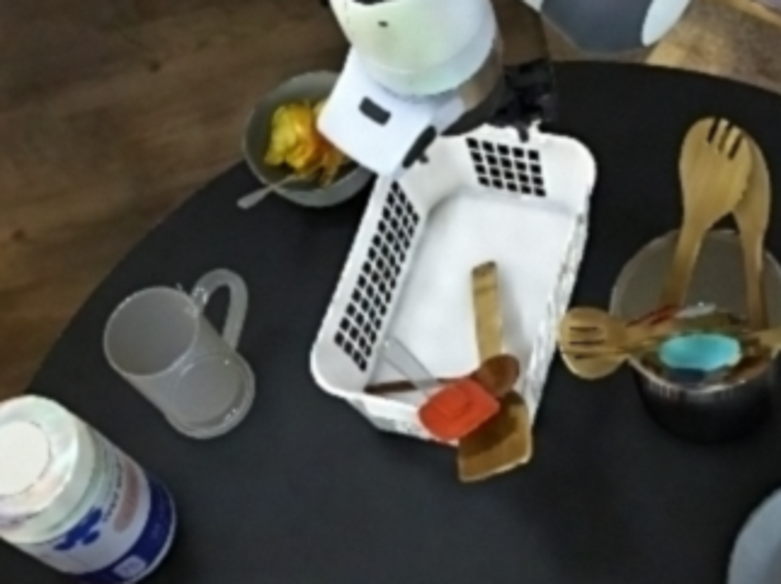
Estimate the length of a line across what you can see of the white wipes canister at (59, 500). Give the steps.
Real span ≈ 10.8 cm
Opposite edges: (25, 552), (102, 436)
Span in pixels = √((102 - 25)² + (552 - 436)²) = 139 px
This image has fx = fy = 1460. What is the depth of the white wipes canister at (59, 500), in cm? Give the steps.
Distance = focal length × real span / span in pixels = 1460 × 10.8 / 139 = 113.4 cm
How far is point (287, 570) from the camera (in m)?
1.287
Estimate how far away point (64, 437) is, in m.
1.149
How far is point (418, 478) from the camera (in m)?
1.310
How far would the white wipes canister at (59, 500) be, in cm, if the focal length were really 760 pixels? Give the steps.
Distance = focal length × real span / span in pixels = 760 × 10.8 / 139 = 59.1 cm
